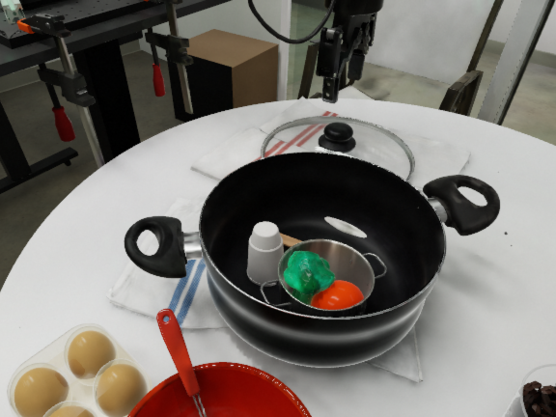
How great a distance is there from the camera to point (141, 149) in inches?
27.70

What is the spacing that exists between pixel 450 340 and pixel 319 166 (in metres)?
0.24

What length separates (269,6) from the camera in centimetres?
198.8

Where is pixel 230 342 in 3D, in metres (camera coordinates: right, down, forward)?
(-0.051, 0.140, 0.427)

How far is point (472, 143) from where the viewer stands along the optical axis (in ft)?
2.43

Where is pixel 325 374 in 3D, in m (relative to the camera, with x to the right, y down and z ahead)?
(0.046, 0.162, 0.406)

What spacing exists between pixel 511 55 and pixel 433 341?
1.31 meters

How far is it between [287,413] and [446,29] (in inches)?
59.44

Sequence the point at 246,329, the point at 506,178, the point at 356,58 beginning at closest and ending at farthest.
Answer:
1. the point at 246,329
2. the point at 356,58
3. the point at 506,178

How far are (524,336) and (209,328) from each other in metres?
0.33

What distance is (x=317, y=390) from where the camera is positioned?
39.3 cm

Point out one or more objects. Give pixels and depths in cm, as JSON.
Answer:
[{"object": "black pot", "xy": [413, 257], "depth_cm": 48.0}]

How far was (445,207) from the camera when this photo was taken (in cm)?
44.6

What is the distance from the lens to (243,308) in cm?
35.7

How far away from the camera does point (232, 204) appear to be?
492 millimetres

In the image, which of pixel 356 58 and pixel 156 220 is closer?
pixel 156 220

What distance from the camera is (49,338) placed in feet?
1.38

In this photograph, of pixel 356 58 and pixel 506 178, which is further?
pixel 506 178
